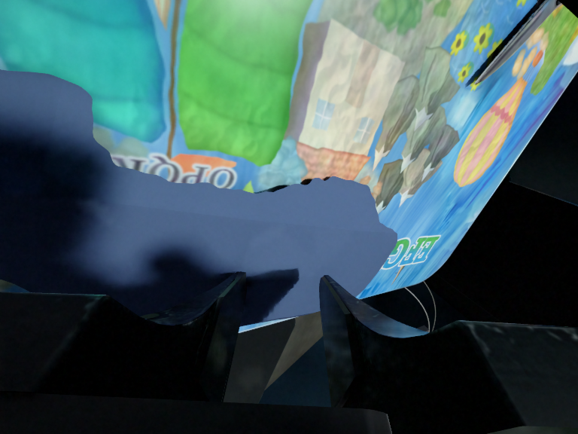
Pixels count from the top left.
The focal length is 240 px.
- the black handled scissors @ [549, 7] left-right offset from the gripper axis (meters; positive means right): +0.19
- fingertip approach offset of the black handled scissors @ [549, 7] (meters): 0.15
